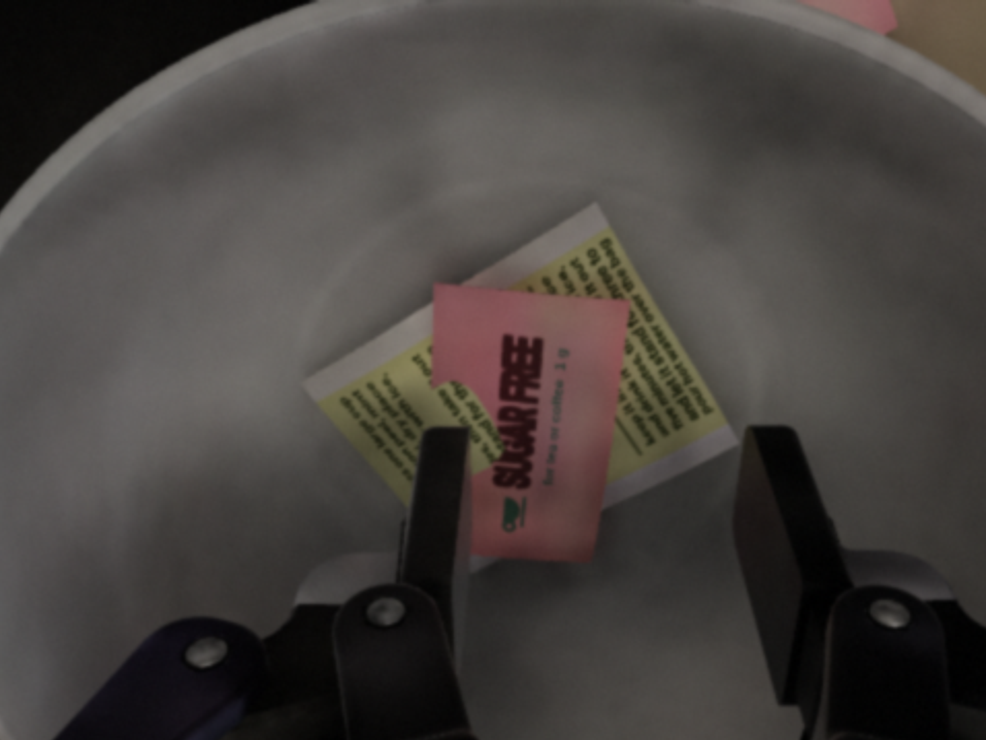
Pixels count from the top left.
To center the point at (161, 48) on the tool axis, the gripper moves 2.8 inches to the left and 2.2 inches up.
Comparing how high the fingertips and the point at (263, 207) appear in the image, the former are lower.
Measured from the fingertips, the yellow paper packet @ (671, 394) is 1.4 inches away.
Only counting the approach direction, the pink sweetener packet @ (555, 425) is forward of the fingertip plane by 1.2 inches.
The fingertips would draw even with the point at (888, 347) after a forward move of 1.0 inches.
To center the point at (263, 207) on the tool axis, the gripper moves 2.1 inches to the left and 1.4 inches up.
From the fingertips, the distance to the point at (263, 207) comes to 2.7 inches.
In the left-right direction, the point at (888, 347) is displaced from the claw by 2.0 inches to the right.
